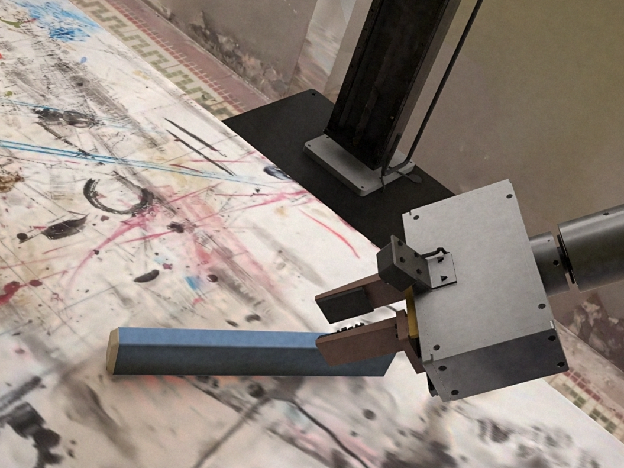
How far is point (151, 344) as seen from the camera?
586 mm

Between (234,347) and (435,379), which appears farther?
(234,347)

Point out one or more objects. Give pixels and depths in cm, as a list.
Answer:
- blue rectangular bar [136,351]: 58.8 cm

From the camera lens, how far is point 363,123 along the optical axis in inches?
63.15

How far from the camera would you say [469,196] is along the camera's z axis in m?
0.59

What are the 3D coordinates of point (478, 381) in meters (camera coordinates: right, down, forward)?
(0.105, 0.093, 0.508)

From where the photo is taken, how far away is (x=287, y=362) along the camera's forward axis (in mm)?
634

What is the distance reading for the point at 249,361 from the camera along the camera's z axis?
623mm

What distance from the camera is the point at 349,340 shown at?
552 mm

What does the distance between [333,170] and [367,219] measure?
0.451 ft

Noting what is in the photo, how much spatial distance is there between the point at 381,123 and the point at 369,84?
0.08m

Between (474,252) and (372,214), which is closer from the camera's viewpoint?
(474,252)

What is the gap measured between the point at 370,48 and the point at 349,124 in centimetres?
17.7

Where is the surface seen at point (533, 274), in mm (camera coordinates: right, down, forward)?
(140, 26, 510)

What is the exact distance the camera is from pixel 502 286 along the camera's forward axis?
514 millimetres

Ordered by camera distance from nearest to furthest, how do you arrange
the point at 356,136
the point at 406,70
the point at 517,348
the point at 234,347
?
1. the point at 517,348
2. the point at 234,347
3. the point at 406,70
4. the point at 356,136

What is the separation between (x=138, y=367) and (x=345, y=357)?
0.15 m

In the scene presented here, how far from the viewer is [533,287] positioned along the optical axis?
503 millimetres
